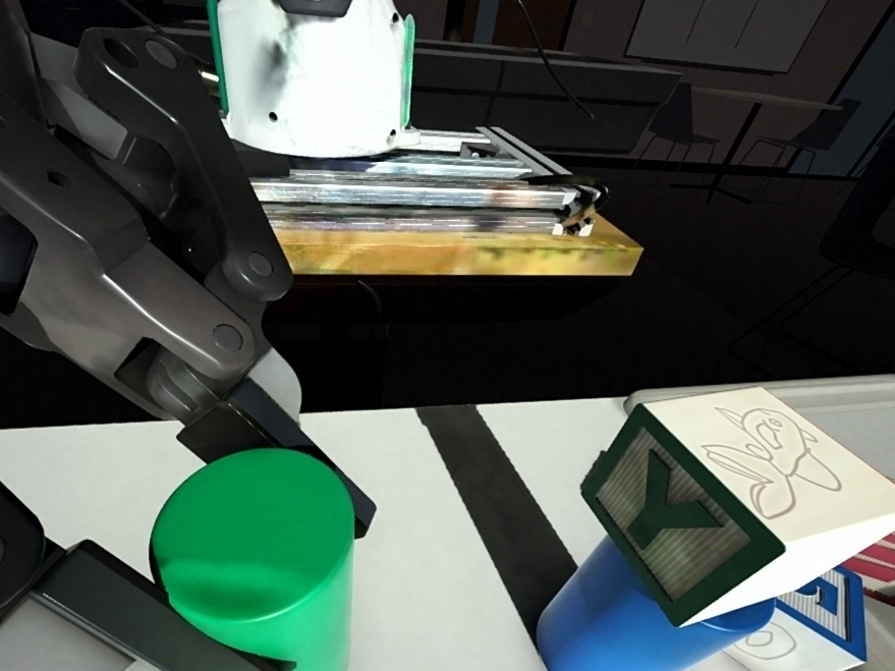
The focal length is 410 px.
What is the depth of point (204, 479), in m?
0.066
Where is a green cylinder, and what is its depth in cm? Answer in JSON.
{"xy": [248, 513], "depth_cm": 6.2}
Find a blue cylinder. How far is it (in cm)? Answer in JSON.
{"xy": [592, 652], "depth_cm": 10.2}
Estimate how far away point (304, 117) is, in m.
0.313
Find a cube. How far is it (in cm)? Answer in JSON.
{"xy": [678, 496], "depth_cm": 7.3}
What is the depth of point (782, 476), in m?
0.067
